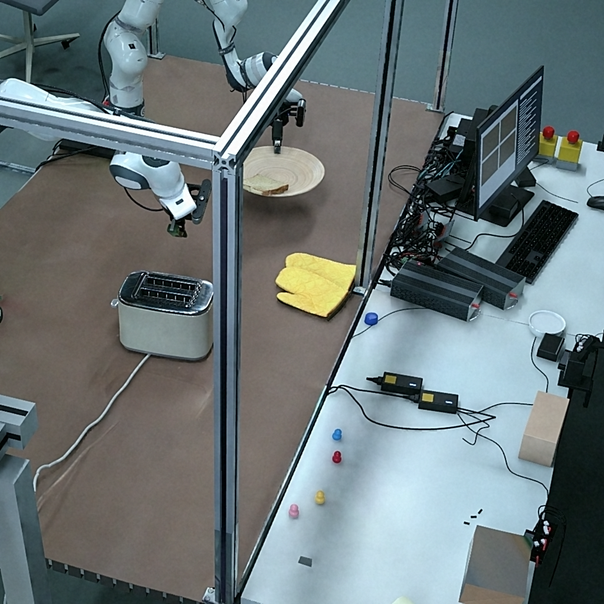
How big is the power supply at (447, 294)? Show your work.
Actual span ~ 26.5 cm
Endpoints: (394, 277), (479, 305)
Apparent span = sqrt((479 - 394)**2 + (305 - 277)**2) = 89 px
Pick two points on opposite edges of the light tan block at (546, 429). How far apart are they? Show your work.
Actual span ~ 8.6 cm
Endpoints: (526, 423), (560, 433)
Apparent span = sqrt((560 - 526)**2 + (433 - 423)**2) = 35 px
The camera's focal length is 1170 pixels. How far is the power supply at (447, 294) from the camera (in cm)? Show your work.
Depth = focal length * actual span / apparent span = 1170 * 26.5 / 89 = 348.4 cm
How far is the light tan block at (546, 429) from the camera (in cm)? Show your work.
Depth = focal length * actual span / apparent span = 1170 * 8.6 / 35 = 287.5 cm
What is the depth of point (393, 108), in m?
4.390
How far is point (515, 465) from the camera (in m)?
2.986
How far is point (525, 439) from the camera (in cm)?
295.9
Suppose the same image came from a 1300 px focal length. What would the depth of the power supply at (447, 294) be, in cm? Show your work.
Depth = focal length * actual span / apparent span = 1300 * 26.5 / 89 = 387.1 cm
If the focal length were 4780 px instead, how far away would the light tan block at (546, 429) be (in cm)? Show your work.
Depth = focal length * actual span / apparent span = 4780 * 8.6 / 35 = 1174.5 cm
